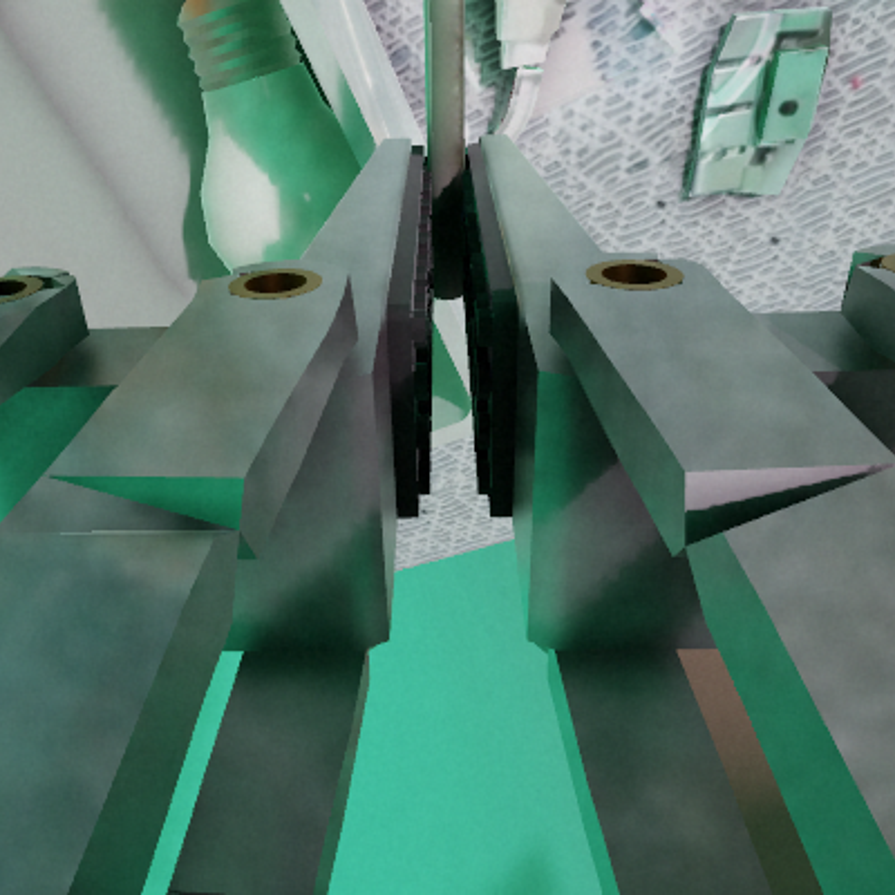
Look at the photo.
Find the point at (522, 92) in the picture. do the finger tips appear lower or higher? In the picture, the finger tips appear lower than the point at (522, 92).
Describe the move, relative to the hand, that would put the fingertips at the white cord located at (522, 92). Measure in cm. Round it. The move is 2 centimeters to the right, 1 centimeter up and 10 centimeters forward.
